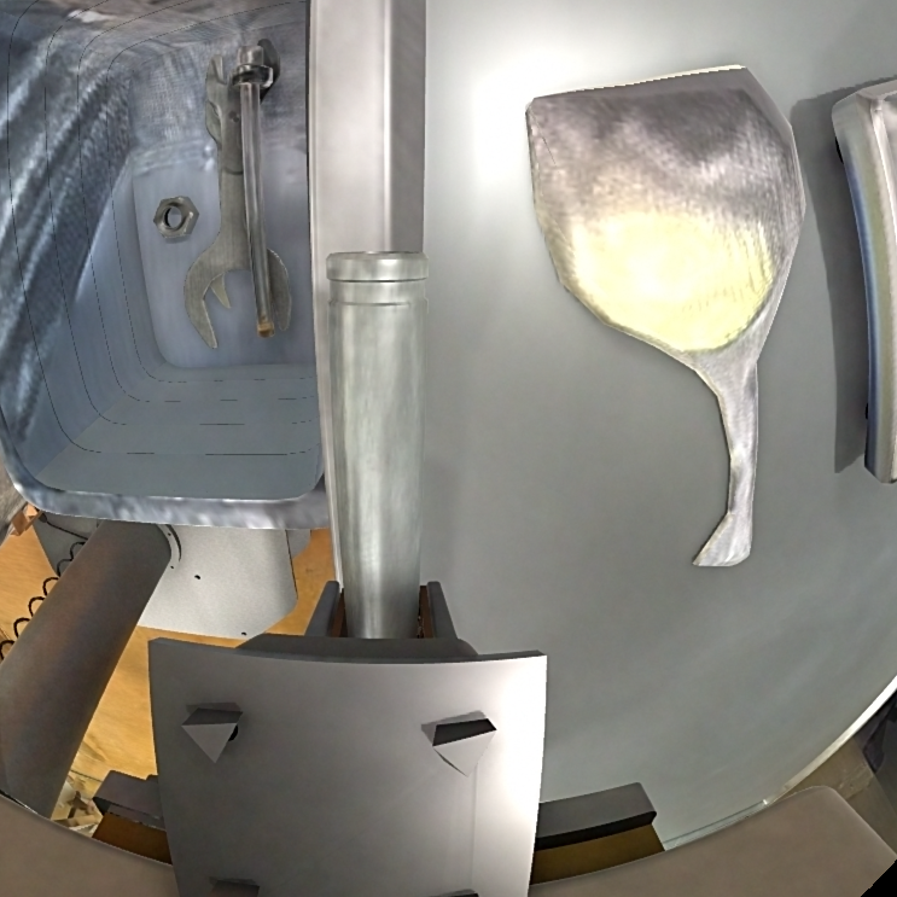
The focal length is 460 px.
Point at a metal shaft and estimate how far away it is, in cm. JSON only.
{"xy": [386, 362], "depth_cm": 8.1}
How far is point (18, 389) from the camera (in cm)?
30.2
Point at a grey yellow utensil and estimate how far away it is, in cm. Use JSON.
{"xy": [695, 191], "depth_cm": 12.6}
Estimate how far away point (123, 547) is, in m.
0.678
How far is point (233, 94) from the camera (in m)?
0.405
